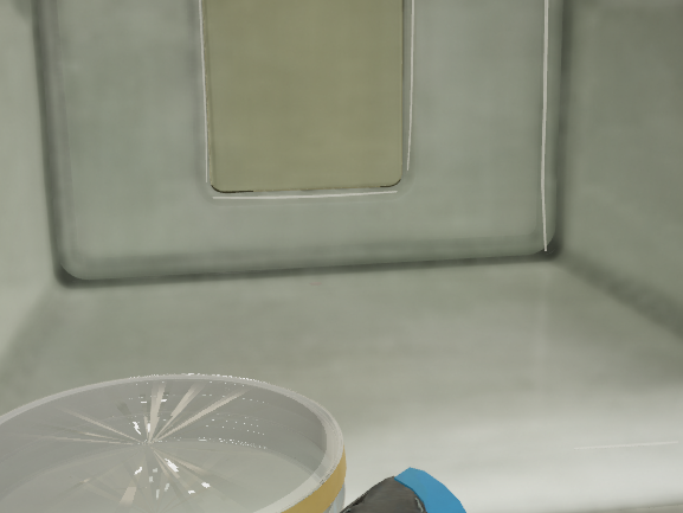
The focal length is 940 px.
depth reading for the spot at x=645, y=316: 15.6 inches.
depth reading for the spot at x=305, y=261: 19.2 inches.
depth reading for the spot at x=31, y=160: 16.5 inches.
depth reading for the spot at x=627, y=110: 16.5 inches.
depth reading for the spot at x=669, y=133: 15.2 inches.
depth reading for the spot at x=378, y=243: 19.4 inches.
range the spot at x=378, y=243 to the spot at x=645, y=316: 5.9 inches.
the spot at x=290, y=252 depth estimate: 19.2 inches.
